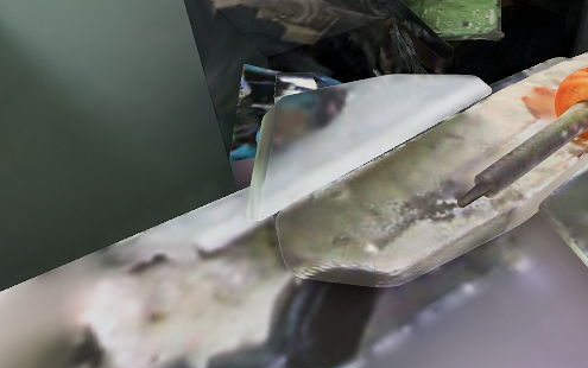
From this vantage point, how far off is the spot at pixel column 327, row 252, in inches? Leave out the unit.
=> 5.5
What's the camera depth reading for the slab located at column 371, row 119, in inches? Leave out the unit.
=> 5.9
From the camera's point of view, which is nearer: the spot at pixel column 4, row 247 or the spot at pixel column 462, row 10?
=> spot at pixel column 462, row 10
How far from the camera would you say the spot at pixel column 88, row 251 is, in inches? Leave out the unit.
=> 43.7
